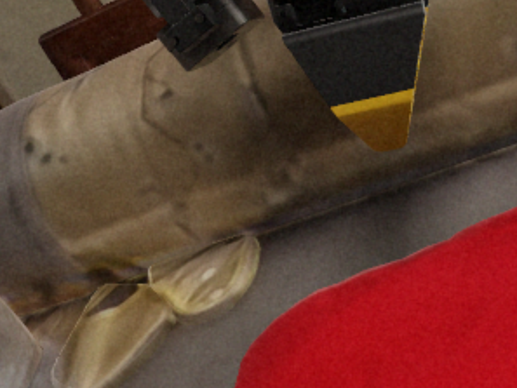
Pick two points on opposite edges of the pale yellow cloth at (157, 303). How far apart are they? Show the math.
Real span ~ 14.9 cm
Endpoints: (52, 377), (253, 236)
Span in pixels = sqrt((253 - 52)**2 + (377 - 236)**2) = 246 px
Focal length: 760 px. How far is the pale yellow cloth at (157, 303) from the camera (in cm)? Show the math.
Distance = focal length * real span / span in pixels = 760 * 14.9 / 246 = 46.0 cm
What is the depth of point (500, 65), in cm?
43.4
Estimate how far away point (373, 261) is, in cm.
43.5
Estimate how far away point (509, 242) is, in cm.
35.0
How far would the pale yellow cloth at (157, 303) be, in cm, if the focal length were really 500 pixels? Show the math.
Distance = focal length * real span / span in pixels = 500 * 14.9 / 246 = 30.3 cm
